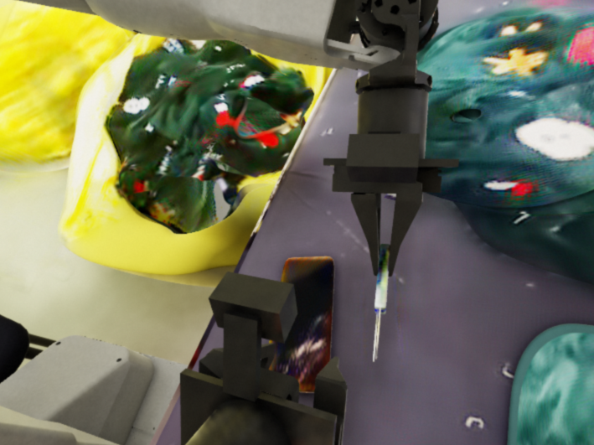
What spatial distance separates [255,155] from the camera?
1145 mm

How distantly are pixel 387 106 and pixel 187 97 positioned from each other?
1102 millimetres

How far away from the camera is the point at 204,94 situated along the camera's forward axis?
120.3cm

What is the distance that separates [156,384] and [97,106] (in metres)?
0.982

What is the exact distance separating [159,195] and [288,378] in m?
1.019

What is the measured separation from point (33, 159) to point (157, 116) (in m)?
0.749

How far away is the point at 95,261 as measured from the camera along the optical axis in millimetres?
1072

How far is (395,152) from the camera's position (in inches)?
8.72

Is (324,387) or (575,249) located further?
(575,249)

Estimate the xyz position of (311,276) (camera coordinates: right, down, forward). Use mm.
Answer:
(18, 68, 466)

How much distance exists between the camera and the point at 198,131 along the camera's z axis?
3.894 feet

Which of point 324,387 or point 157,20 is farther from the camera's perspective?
point 157,20

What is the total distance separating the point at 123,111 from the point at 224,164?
59.6 cm

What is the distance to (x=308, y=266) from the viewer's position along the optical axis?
1.560 feet

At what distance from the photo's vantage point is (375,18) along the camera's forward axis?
0.276 meters

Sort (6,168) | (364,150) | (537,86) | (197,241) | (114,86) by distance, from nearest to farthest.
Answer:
(364,150) → (537,86) → (197,241) → (114,86) → (6,168)

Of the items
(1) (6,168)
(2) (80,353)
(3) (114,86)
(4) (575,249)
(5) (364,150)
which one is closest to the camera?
(5) (364,150)

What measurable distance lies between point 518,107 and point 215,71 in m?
1.097

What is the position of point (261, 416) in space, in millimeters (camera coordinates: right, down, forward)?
(-20, 111, 213)

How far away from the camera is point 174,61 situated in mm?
1472

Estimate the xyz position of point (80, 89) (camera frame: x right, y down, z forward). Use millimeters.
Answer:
(-936, -574, 1584)

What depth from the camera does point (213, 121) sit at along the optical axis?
1180 millimetres
